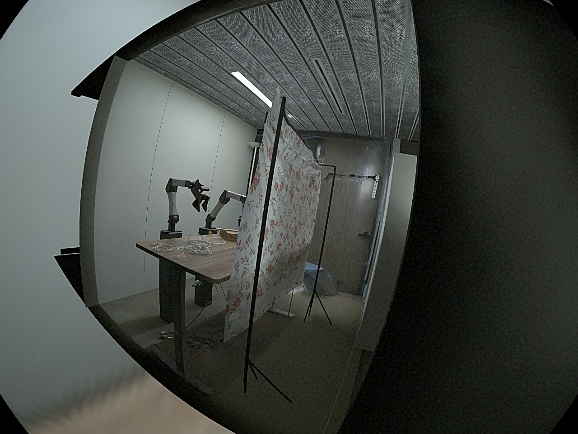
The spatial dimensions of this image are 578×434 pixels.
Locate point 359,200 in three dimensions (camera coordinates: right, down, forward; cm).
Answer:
(104.1, -24.3, 332.8)

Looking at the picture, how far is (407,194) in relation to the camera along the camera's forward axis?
177.9 cm

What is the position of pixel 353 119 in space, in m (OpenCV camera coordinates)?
(0.827, -1.257, 2.745)

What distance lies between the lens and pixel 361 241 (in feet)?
10.874

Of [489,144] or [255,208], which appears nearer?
[489,144]

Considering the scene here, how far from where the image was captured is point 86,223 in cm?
153.8

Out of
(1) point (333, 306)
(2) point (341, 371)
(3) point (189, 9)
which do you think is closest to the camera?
(3) point (189, 9)

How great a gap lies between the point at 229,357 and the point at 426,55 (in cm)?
218.5

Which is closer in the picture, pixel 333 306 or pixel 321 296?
pixel 333 306

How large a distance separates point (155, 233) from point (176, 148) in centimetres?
102.2

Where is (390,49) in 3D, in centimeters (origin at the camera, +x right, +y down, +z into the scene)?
(70.2, -115.9, 121.9)

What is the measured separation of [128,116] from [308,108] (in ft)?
6.725

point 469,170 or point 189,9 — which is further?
point 189,9

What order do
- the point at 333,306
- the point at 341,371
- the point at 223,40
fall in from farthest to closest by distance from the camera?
the point at 333,306
the point at 341,371
the point at 223,40

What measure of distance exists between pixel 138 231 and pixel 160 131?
1.095 m

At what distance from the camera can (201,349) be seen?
1.594 meters

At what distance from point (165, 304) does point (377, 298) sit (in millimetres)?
1914

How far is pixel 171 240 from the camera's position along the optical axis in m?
1.554

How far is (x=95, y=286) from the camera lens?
1.663 metres

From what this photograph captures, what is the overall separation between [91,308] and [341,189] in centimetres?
352.8

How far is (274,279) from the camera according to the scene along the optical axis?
5.328ft

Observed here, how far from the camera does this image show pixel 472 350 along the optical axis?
55.6 cm

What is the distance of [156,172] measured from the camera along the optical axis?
2.231 meters
